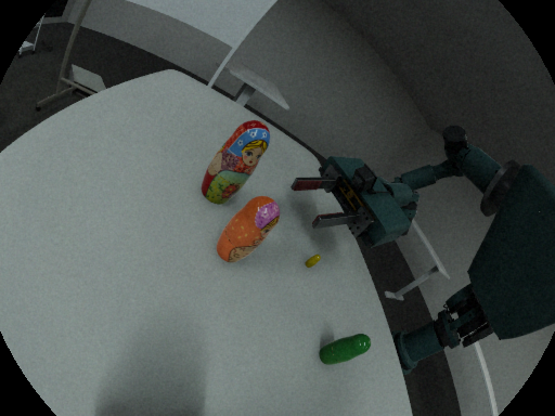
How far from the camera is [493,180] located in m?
0.281

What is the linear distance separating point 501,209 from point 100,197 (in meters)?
0.688

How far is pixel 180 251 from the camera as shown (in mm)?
201

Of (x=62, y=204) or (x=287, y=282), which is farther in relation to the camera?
(x=287, y=282)

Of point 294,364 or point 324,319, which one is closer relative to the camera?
point 294,364

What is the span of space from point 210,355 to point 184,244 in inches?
4.69

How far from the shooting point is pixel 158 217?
0.209 metres

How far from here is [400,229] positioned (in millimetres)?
257

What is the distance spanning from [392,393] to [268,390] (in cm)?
26.0

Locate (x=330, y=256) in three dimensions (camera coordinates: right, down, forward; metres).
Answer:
(0.102, 0.094, 0.391)

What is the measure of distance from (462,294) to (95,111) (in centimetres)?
88.6

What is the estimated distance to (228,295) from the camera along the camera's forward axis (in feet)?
0.666

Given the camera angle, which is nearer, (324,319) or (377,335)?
(324,319)

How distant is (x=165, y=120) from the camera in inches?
13.33

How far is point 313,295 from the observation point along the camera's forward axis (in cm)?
28.6

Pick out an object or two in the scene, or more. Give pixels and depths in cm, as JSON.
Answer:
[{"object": "green doll", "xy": [352, 349], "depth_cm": 18.2}, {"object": "orange doll", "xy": [265, 215], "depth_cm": 19.0}]

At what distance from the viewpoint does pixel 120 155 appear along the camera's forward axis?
21.9cm

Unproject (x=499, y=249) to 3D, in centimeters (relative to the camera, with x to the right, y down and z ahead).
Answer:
(47.2, 8.9, 25.7)
